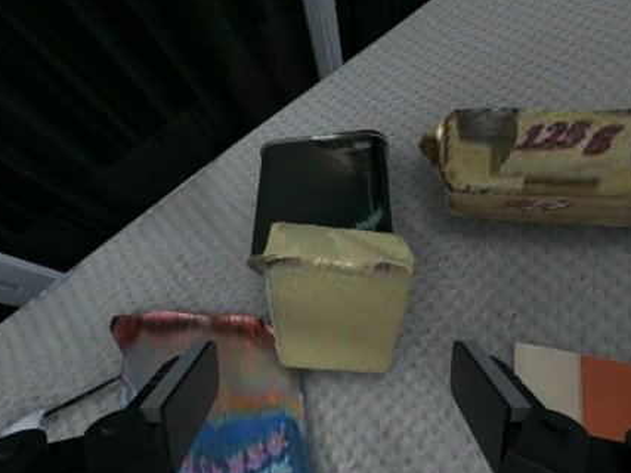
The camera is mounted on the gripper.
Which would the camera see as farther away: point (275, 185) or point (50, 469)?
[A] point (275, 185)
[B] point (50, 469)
[A]

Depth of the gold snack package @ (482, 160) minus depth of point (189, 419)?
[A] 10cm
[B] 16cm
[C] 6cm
[A]

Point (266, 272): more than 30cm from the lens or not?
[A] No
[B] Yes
[A]

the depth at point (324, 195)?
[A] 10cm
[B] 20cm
[B]

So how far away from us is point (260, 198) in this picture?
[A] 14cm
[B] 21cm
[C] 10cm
[B]

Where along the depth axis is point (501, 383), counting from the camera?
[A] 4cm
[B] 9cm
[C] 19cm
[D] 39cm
[B]

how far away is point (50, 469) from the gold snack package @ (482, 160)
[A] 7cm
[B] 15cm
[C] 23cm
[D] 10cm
[C]

